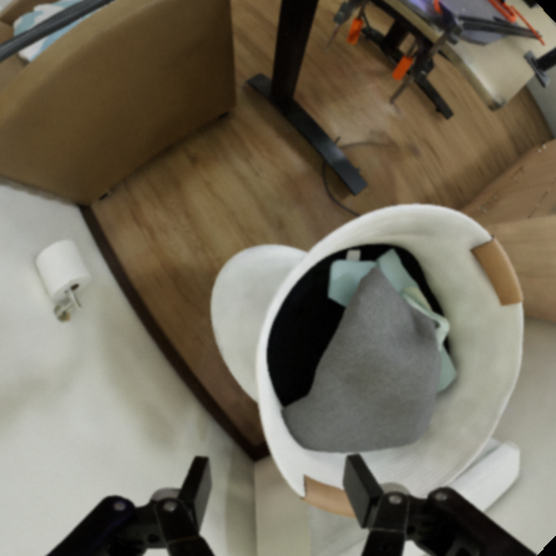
[request] Tell me the distance from the camera to the spot at (498,150). Give it in centimeters. Digits only.
[reply] 113.5
[request] whats closer to the camera the white toilet paper roll at (59,261) or the gray towel at (367,368)
[reply] gray towel
[request] Depth reading at the spot at (263,129)? Give it in centimeters. Digits only.
[reply] 99.3
[request] How far away does the spot at (234,327) sit from the point where this was shot? Give it in centimeters. Digits only.
[reply] 59.7
[request] Estimate, in the real 3D scene, the distance from the white toilet paper roll at (59,261) to the spot at (34,469). Give it in centimeters. Digits only.
[reply] 43.2
[request] Estimate the camera's range to the spot at (30,262). Give it in centimeters. Digits only.
[reply] 45.8
